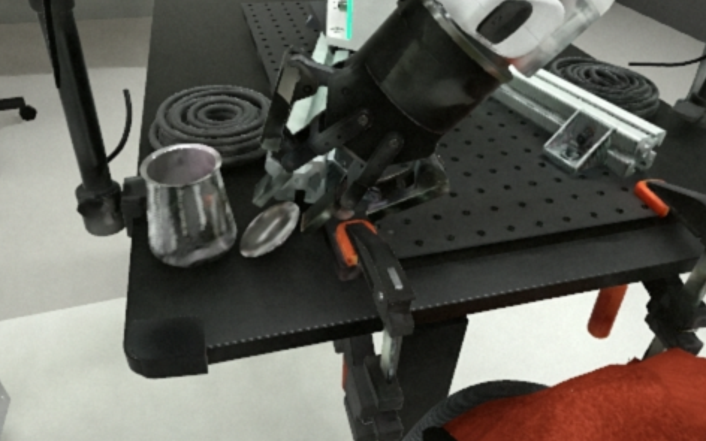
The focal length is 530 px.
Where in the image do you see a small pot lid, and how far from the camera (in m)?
[272, 227], 0.392 m

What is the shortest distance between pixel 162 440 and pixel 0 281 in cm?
66.2

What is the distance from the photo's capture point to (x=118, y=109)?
2088 millimetres

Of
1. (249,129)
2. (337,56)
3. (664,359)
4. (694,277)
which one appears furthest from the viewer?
(337,56)

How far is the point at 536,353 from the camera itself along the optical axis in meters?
1.296

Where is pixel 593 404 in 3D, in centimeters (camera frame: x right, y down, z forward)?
(15.5, 11.8, 34.8)

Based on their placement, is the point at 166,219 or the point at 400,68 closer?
the point at 400,68

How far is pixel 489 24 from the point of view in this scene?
0.735 ft

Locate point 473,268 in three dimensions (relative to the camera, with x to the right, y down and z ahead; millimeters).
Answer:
(89, 35, 393)

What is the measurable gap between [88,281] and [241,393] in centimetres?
54.2

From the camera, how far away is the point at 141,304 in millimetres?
351

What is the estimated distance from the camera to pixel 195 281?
368 mm

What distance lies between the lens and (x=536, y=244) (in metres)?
0.411

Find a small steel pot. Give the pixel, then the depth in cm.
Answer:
[183, 181], 39.6 cm

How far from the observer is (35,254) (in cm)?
145.8

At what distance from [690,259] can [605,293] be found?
115mm

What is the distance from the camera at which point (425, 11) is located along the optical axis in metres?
0.269

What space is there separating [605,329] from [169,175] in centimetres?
43.7

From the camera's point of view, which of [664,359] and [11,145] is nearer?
[664,359]
